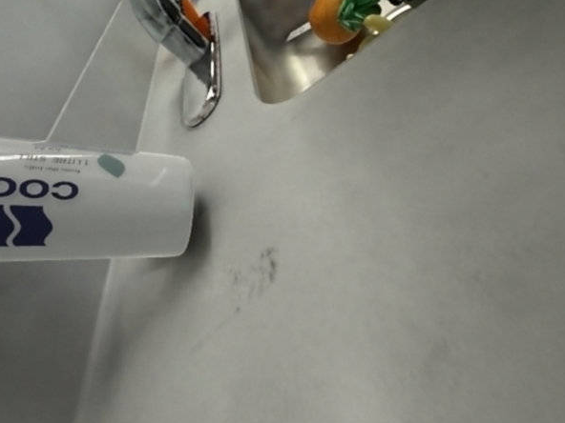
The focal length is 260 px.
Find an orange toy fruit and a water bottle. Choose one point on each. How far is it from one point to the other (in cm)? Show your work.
Orange toy fruit: at (338, 26), depth ≈ 35.9 cm
Water bottle: at (8, 187), depth ≈ 13.0 cm
Difference in the image plane ≈ 33.2 cm
Depth difference = 35.9 − 13.0 = 22.9 cm
Distance = √(difference in the image plane² + depth difference²) = √(33.2² + 22.9²) = 40.3 cm
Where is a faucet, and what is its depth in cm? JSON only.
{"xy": [157, 3], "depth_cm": 28.1}
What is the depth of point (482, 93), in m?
0.109
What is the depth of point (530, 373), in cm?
7.2
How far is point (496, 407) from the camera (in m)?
0.073
